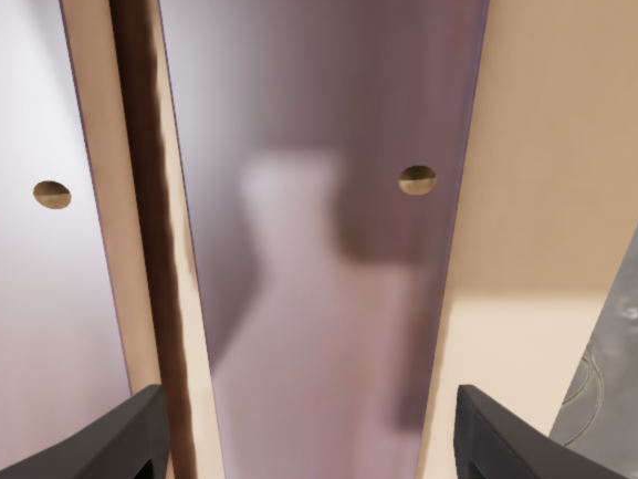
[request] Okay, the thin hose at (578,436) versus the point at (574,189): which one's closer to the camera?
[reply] point at (574,189)
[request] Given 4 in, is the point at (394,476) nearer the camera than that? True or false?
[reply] False.
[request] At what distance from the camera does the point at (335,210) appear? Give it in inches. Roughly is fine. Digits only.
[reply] 5
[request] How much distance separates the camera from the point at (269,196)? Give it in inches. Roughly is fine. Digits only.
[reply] 5
